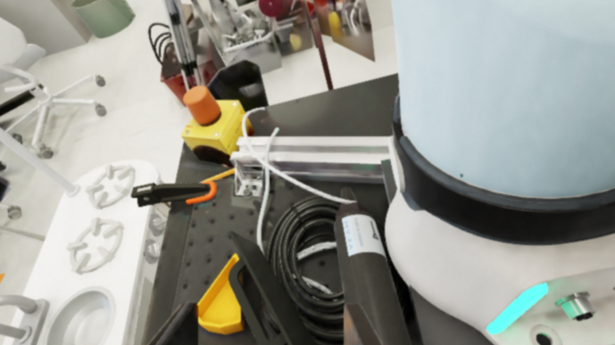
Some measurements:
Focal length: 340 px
Can you tell me how I should move the hand, sideways, vertically and forward or back, to get to the black flat bracket located at 295,324? (in cm) Round it. Don't use digits.
Answer: Right one centimetre, down seven centimetres, forward fifteen centimetres.
Shift the hand to face the spot at pixel 314,184: how much over and up or down? (in cm) Round it. Don't use digits.
Answer: Right four centimetres, up four centimetres.
from the fingertips, is the black orange clamp located at 187,192 under 70 centimetres away
Answer: Yes.
Right or left: which way to slide the gripper toward the spot at pixel 235,318?
Answer: Left.
Along the approach direction, how far must the gripper still advance to reach the spot at pixel 314,184? (in cm) Round it. Don't use digits.
Answer: Twenty-eight centimetres.
